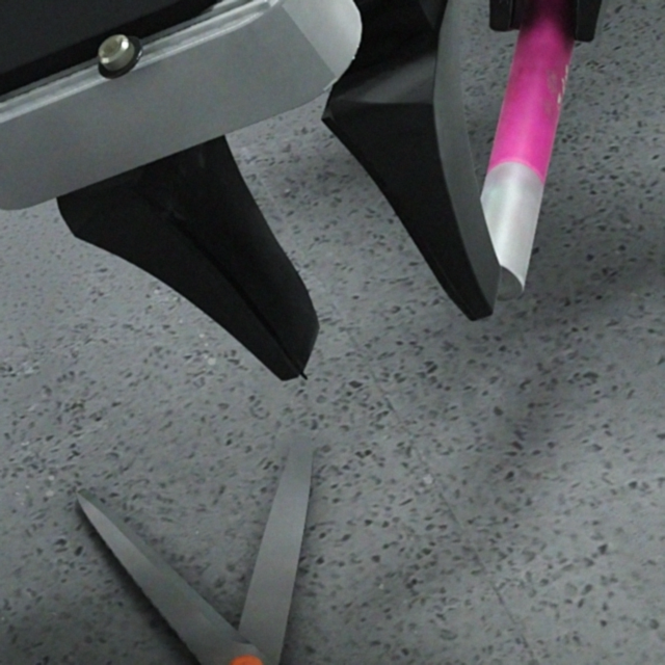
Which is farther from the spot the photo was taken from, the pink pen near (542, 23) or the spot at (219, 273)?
Of the pair the pink pen near (542, 23) and the spot at (219, 273), the one farther out is the pink pen near (542, 23).
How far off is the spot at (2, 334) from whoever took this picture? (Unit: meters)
The camera depth at the spot at (2, 334) is 0.589m.
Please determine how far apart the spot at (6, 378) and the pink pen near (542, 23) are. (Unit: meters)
The 3D distance between the spot at (6, 378) and the pink pen near (542, 23) comes to 0.191m.
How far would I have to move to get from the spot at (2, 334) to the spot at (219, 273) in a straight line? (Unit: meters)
The real-world distance between the spot at (2, 334) and the spot at (219, 273) is approximately 0.175m.
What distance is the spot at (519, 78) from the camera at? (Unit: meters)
From where the picture was taken, the spot at (519, 78) is about 0.509m away.
